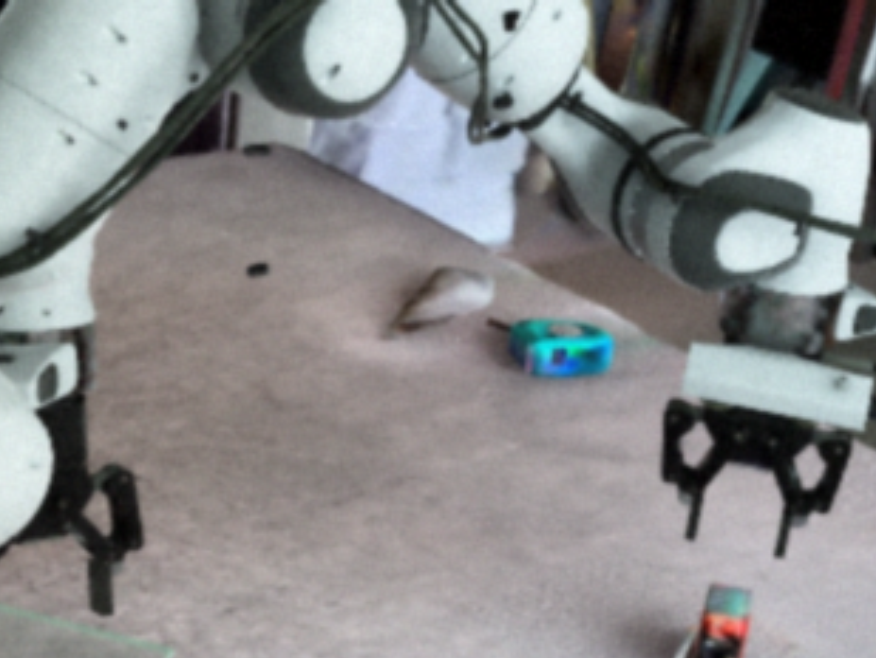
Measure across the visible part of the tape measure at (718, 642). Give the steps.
Real size: about 4.9 cm
Opposite edges: (686, 629), (742, 653)
Apparent size = sqrt((742 - 686)^2 + (653 - 629)^2) = 61 px
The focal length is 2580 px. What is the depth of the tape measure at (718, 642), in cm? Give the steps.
Depth = focal length * real size / apparent size = 2580 * 4.9 / 61 = 207.2 cm
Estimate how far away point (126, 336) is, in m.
2.433
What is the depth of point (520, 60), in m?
1.586
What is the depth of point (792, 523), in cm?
193.6
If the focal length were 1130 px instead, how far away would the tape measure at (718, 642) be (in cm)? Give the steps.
Depth = focal length * real size / apparent size = 1130 * 4.9 / 61 = 90.8 cm
